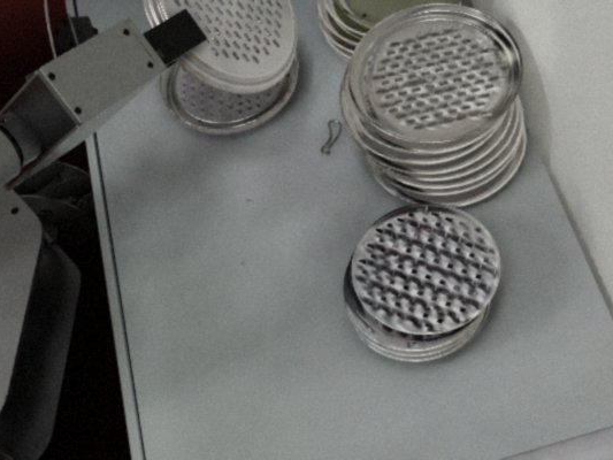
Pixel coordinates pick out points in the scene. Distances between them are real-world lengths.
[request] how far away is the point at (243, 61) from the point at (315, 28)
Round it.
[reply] Estimated: 9 inches.
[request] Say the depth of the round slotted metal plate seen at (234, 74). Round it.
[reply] 31 inches or so.
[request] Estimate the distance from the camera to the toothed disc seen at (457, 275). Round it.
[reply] Looks like 30 inches.
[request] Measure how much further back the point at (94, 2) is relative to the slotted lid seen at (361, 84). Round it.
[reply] by 9 inches
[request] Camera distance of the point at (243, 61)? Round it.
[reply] 31 inches, roughly.
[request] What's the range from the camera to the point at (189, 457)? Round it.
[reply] Around 31 inches.
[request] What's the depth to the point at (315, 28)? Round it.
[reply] I'd say 40 inches.
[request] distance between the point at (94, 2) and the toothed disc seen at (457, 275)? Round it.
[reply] Estimated: 22 inches.
